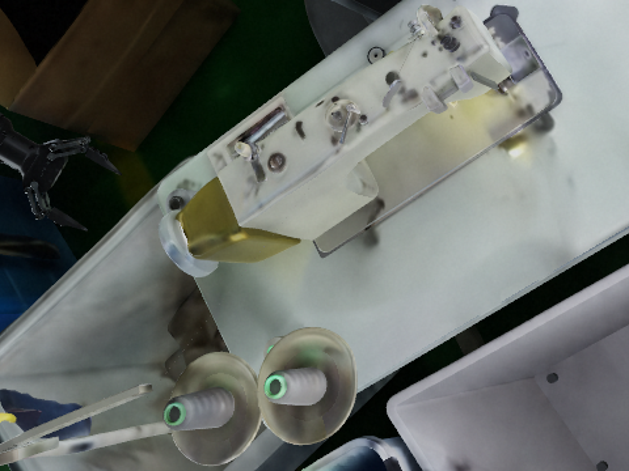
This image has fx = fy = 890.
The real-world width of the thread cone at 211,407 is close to 0.05 m.
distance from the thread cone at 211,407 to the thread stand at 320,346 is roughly 0.16 m
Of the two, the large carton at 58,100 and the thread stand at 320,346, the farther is the large carton.
